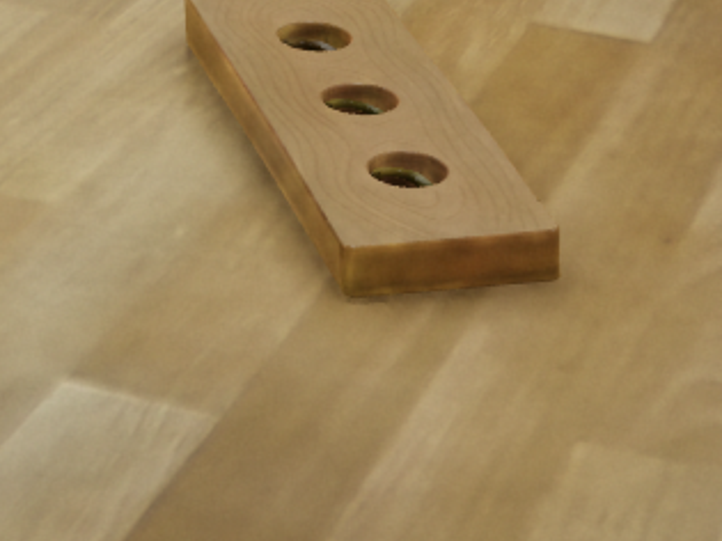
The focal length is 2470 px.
please estimate depth for the brown flat block at pixel (422, 173)
45.7 cm

From the camera, how far is the point at (583, 452)?
38.6 cm

More than 80 cm between the camera and the point at (333, 432)?
nope

Depth to the point at (473, 328), please.
41.9 cm

